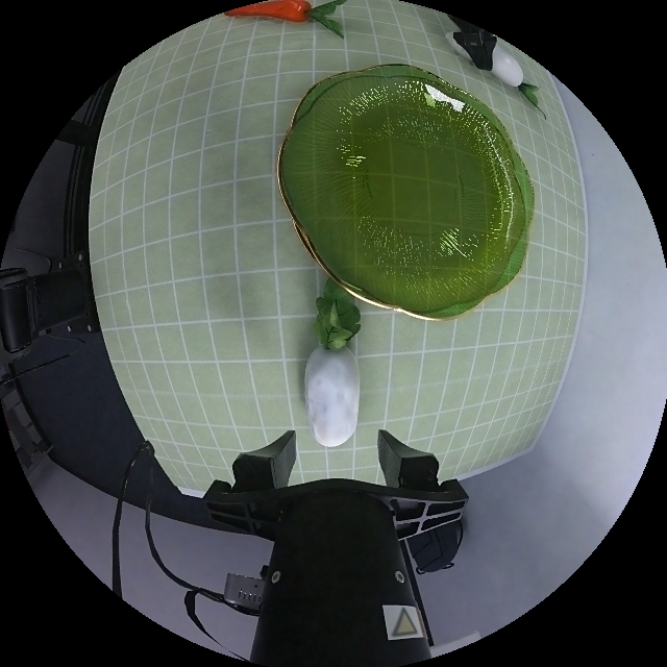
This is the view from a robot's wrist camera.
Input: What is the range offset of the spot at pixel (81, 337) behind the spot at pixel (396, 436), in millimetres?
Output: My estimate is 623 mm.
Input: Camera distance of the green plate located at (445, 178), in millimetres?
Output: 175 mm, roughly.
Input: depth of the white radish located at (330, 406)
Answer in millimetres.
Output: The depth is 204 mm.
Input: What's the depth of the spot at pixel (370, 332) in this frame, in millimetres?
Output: It's about 242 mm away.
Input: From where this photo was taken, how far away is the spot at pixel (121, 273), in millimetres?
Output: Around 196 mm.
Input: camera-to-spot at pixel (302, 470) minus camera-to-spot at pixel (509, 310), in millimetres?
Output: Approximately 60 mm.
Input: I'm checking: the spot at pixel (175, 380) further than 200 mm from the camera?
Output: yes
